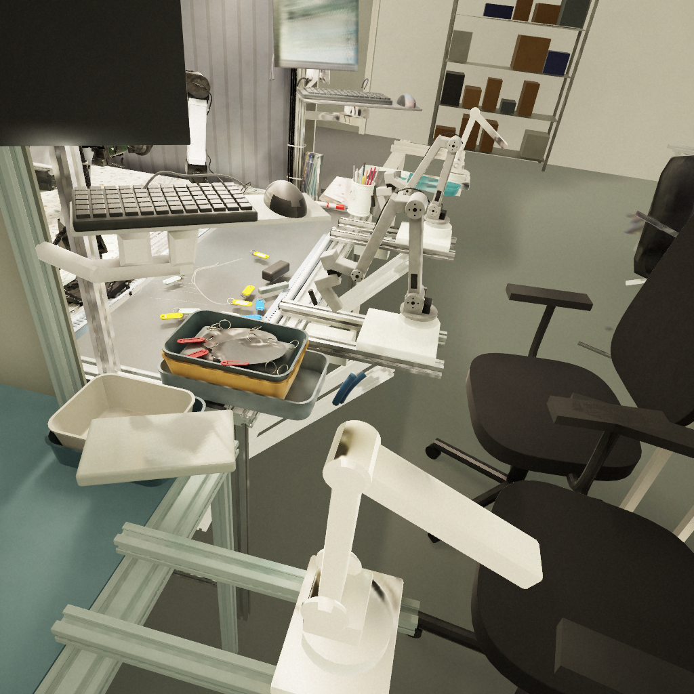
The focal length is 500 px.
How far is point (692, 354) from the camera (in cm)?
122.1
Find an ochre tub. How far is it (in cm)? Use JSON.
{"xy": [257, 386], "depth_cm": 87.7}
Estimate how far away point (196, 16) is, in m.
1.677
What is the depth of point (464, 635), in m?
1.261
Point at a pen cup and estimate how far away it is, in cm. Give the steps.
Pixel: (358, 194)
Opposite edges: (357, 216), (362, 185)
Size in the image = sqrt((362 - 357)^2 + (216 - 185)^2) = 31 px
Real size: about 11.2 cm
Depth = focal length * real size / size in the image = 500 * 11.2 / 31 = 180.6 cm
